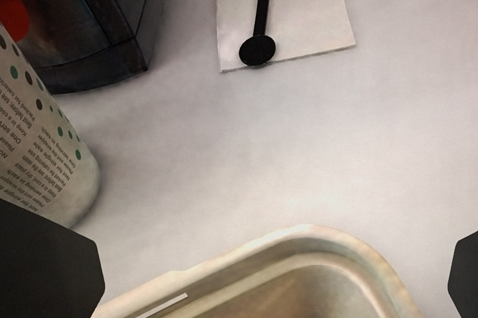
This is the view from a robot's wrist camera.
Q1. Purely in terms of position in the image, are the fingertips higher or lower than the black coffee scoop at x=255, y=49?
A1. lower

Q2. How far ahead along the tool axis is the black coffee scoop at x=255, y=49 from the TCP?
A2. 20.4 cm

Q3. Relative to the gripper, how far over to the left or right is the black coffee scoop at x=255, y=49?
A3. left: 1.4 cm

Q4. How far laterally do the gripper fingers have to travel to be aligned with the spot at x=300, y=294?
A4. right: 0.8 cm

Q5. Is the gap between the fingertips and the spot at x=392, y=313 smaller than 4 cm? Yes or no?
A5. no

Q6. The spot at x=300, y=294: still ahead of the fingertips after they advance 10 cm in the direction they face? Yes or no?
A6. no

